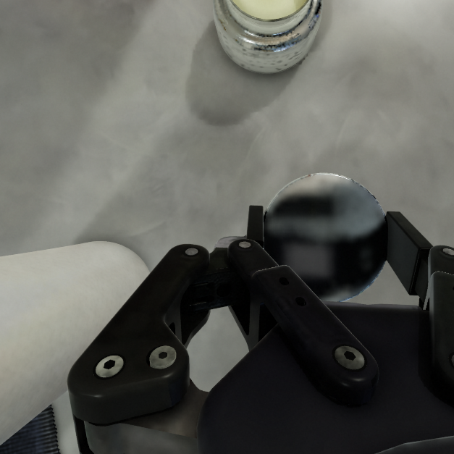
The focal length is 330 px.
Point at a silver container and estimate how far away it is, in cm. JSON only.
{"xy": [263, 6], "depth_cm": 22.5}
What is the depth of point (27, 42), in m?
0.27
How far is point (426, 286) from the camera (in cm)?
12.4
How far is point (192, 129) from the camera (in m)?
0.26
